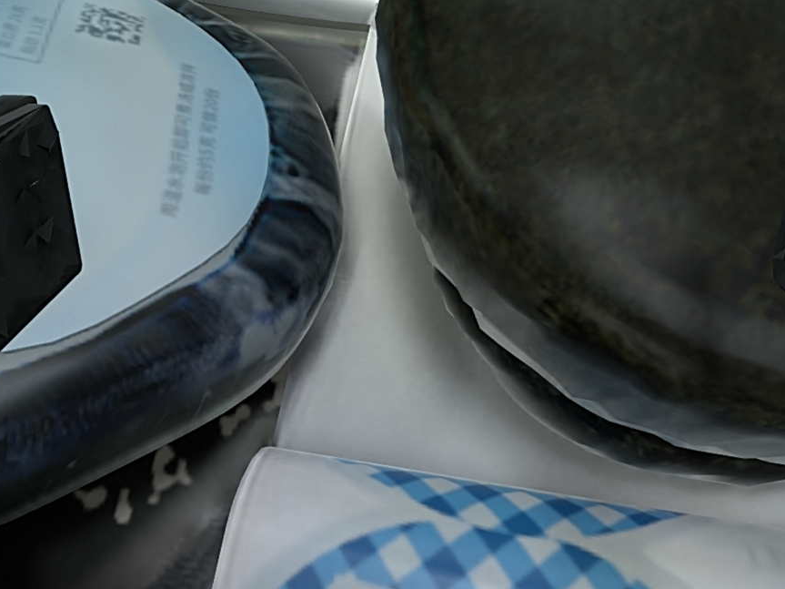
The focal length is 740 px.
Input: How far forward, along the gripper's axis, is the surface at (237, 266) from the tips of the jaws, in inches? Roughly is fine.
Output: I'd say 4 inches.
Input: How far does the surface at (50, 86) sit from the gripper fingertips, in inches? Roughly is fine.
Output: It measures 6 inches.
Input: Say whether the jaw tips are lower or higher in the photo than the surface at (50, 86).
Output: In the photo, the jaw tips appear lower than the surface at (50, 86).
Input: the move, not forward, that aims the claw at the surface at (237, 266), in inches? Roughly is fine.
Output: About 2 inches to the left and 2 inches down.
